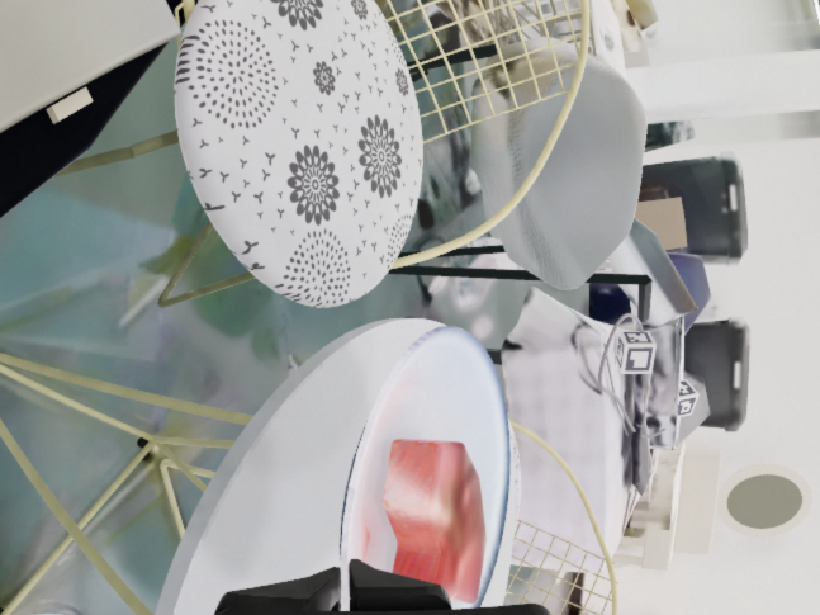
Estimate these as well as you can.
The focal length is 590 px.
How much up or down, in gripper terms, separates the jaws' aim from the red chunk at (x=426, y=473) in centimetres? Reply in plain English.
2.9 cm up.
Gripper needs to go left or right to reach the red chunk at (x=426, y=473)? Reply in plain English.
Right for the red chunk at (x=426, y=473).
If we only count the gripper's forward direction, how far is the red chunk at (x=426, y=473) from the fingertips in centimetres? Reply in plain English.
3.0 cm ahead.
